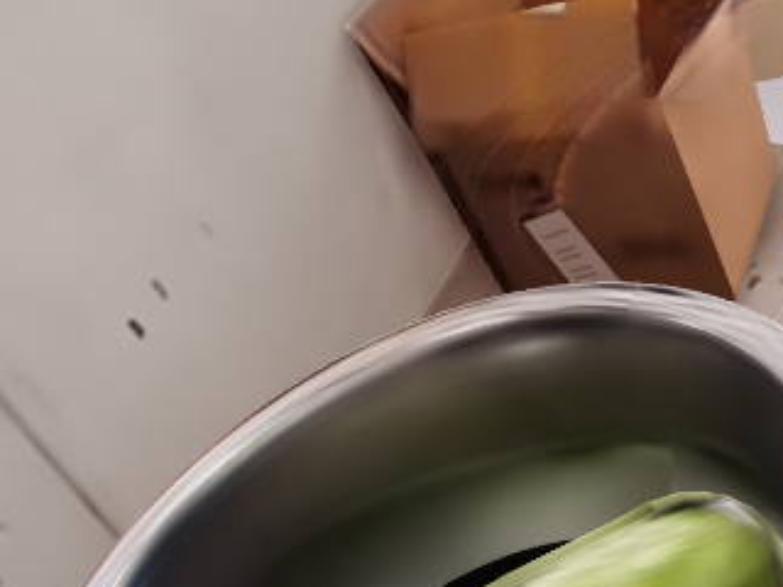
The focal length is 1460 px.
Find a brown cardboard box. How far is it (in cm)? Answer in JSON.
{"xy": [568, 57], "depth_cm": 163.4}
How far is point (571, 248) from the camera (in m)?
1.804
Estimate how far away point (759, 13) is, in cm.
164.3
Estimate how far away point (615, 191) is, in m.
1.740
